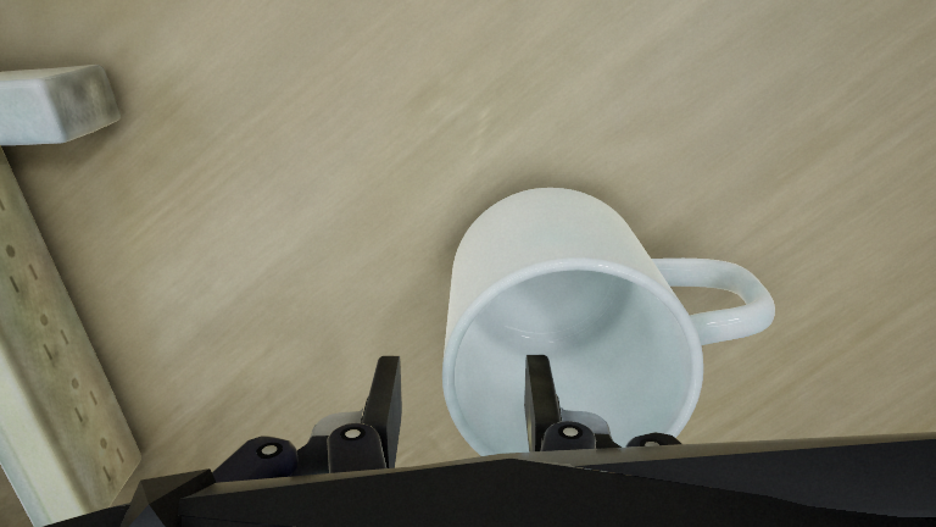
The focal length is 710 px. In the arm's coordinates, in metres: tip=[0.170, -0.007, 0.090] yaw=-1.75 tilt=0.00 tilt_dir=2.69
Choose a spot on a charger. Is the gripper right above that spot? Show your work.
Charger: at (24, 110)
Spot straight below the gripper: (464, 285)
Offset right in the picture ≈ -0.142 m
Offset up in the picture ≈ 0.074 m
Picture right, in the arm's axes = (cos(yaw), sin(yaw)) = (cos(-1.75), sin(-1.75)) = (-0.178, -0.984)
Picture up, in the arm's axes = (-sin(yaw), cos(yaw)) = (0.984, -0.178)
Move = offset right × picture right + offset up × picture up = -0.142 × (-0.178, -0.984) + 0.074 × (0.984, -0.178) = (0.098, 0.127) m
Target = tip + move = (0.170, -0.007) + (0.098, 0.127) = (0.268, 0.120) m
Distance to move = √(0.098² + 0.127²) = 0.160 m
Lined up (within 0.02 m)? 0.160 ≥ 0.02, so no
